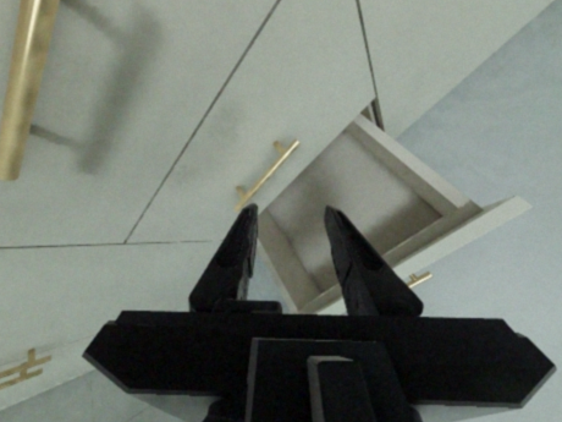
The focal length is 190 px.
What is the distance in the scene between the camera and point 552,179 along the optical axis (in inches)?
16.70

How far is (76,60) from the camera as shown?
0.122 metres

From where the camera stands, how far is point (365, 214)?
0.480 meters

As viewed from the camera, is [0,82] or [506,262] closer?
[0,82]

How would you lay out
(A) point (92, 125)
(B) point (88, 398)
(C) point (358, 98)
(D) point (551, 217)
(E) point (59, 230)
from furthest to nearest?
(B) point (88, 398) > (D) point (551, 217) > (C) point (358, 98) > (E) point (59, 230) > (A) point (92, 125)

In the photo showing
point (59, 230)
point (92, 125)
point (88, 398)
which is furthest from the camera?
point (88, 398)

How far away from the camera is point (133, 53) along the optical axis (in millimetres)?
134

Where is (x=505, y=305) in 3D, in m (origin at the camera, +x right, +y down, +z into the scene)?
(0.497, 0.210, 0.441)

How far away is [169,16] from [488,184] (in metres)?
0.674

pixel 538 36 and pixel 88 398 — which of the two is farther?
pixel 88 398

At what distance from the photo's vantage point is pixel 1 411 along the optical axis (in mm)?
536

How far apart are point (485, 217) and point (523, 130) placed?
41.8cm

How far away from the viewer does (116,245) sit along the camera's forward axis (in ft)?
0.886

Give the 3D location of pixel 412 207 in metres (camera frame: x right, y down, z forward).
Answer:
(0.290, -0.007, 0.432)

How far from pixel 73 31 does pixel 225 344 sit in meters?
0.196

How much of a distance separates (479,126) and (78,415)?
1.501 metres

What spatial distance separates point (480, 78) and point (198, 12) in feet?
2.299

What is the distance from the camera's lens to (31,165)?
0.494 ft

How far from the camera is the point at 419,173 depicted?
0.316 m

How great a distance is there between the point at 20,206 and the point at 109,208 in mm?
63

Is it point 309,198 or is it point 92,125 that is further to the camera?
point 309,198

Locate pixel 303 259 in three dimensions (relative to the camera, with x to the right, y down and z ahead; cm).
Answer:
(6.4, 14.4, 55.6)

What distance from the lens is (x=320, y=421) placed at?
0.026 m
